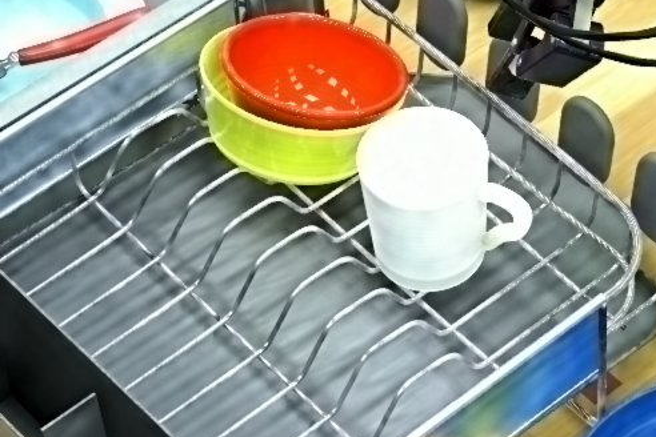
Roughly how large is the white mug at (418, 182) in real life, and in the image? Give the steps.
Actual size ≈ 10.3 cm
Endpoints: (378, 120), (476, 270)
Size in pixels = √((476 - 378)² + (270 - 120)²) = 179 px
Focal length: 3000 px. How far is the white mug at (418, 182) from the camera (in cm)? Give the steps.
Depth = focal length × actual size / size in pixels = 3000 × 10.3 / 179 = 172.6 cm
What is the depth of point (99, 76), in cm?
171.7
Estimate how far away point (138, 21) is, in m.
1.75
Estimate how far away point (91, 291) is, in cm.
172.3
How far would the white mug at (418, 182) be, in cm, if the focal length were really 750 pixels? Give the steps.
Depth = focal length × actual size / size in pixels = 750 × 10.3 / 179 = 43.2 cm
